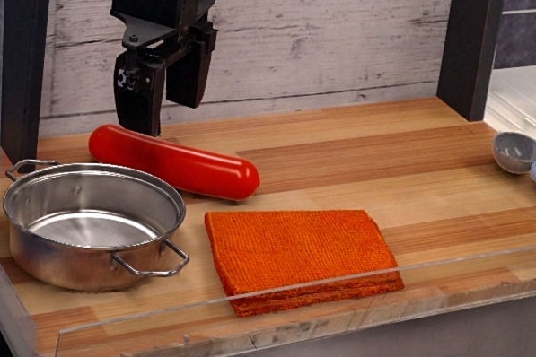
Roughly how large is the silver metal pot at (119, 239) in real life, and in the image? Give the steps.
Physical span ≈ 8.9 cm
Edge pixels: (9, 221), (174, 231)
Span in pixels = √((174 − 9)² + (231 − 221)²) = 165 px
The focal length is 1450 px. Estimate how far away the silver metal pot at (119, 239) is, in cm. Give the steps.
Depth = focal length × physical span ÷ span in pixels = 1450 × 8.9 ÷ 165 = 78.2 cm
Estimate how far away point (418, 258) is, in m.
0.871
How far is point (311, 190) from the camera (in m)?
0.935
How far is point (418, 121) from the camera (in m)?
1.057
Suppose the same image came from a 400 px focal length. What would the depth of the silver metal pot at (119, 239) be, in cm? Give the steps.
Depth = focal length × physical span ÷ span in pixels = 400 × 8.9 ÷ 165 = 21.6 cm
